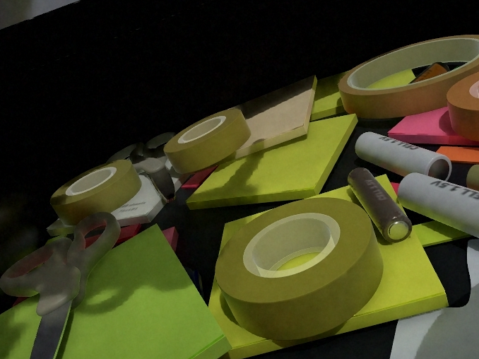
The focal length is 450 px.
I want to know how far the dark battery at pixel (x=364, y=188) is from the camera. 6.7 in from the camera.
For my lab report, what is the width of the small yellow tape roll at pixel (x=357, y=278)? Roughly 1.9 in.
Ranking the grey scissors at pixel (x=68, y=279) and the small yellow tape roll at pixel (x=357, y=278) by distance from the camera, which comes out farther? The grey scissors, it's more distant.
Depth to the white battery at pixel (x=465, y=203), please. Looks like 5.6 in.
